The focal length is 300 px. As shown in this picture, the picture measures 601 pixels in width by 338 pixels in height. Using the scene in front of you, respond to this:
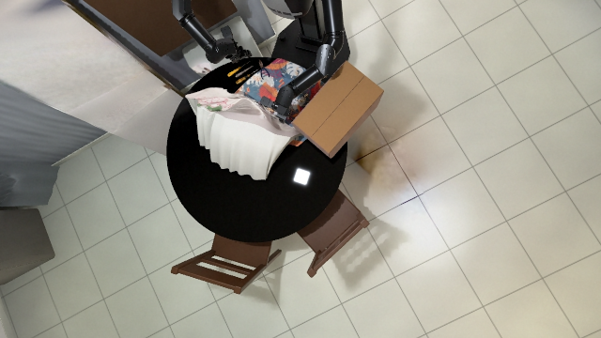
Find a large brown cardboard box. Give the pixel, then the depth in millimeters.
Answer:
(356, 90), 1463 millimeters

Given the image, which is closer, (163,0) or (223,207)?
(163,0)

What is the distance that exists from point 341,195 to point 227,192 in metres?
0.718

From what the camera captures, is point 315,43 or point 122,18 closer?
point 122,18

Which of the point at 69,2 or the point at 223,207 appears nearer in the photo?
the point at 69,2

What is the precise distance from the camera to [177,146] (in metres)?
1.903

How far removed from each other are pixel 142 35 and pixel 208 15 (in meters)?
0.382

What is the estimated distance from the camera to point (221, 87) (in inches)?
74.35

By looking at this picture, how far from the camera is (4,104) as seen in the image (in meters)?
1.916

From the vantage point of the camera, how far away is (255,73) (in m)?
1.860

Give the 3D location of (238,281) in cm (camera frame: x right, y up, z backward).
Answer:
(-33.2, -60.6, -164.5)

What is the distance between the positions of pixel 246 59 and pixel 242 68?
0.057 metres

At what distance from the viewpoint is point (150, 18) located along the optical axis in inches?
62.34

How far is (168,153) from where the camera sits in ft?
6.260

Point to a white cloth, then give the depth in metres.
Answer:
(249,137), 1.634 metres

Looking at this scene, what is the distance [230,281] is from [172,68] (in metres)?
1.691

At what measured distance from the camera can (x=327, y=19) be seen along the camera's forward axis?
1322 mm

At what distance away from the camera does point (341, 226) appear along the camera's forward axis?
77.17 inches

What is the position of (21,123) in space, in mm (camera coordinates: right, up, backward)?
(-1964, 320, -2140)
